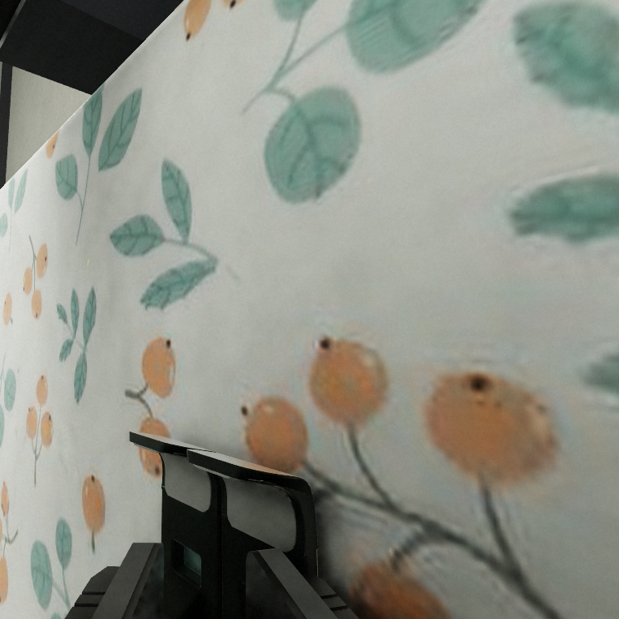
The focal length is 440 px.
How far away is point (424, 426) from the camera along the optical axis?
0.091 m

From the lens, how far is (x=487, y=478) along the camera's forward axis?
0.277ft

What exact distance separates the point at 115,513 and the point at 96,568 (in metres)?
0.031

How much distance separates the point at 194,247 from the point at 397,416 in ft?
0.281

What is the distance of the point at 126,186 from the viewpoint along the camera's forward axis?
17.9 centimetres

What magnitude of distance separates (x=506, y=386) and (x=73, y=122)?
0.252 m

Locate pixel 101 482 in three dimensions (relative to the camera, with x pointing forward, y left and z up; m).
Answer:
(0.179, 0.091, -0.074)

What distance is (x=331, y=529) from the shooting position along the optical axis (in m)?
0.104

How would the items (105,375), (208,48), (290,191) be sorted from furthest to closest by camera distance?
(105,375)
(208,48)
(290,191)

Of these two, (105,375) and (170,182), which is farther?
(105,375)

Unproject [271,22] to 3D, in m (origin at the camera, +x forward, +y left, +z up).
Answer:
(0.124, 0.012, 0.084)

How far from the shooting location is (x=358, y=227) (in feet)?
0.336

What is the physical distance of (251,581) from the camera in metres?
0.097

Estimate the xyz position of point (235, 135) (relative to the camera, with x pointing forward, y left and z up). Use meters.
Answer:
(0.132, 0.024, 0.054)

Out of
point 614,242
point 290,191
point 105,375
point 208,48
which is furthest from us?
point 105,375

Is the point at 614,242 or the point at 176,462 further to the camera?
the point at 176,462

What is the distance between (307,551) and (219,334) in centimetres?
6.2

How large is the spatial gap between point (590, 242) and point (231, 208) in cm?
8.9

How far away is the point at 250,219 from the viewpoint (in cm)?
12.6

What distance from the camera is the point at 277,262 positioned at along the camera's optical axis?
0.118 meters

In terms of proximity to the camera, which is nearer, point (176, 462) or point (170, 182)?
point (176, 462)

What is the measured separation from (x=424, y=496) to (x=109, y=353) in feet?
0.469

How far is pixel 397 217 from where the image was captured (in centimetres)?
9.6
